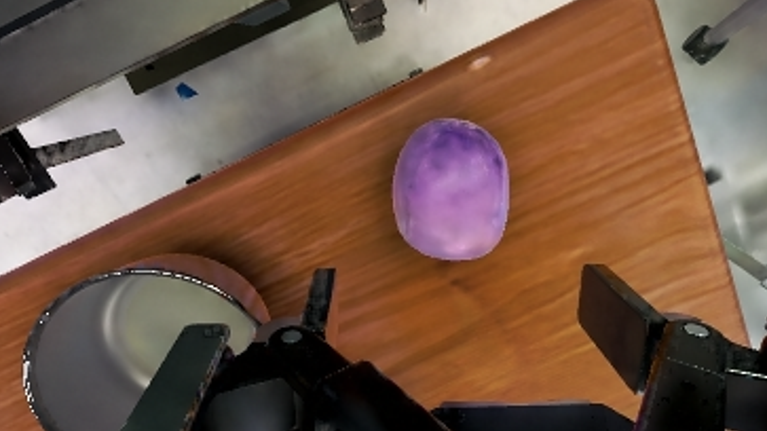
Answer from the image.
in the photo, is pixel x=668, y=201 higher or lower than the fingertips Higher.
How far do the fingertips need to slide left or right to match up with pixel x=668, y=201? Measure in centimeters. 14.2 centimeters right.
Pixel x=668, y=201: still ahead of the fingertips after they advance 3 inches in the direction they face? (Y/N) Y.
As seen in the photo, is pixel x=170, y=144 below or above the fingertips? Above.
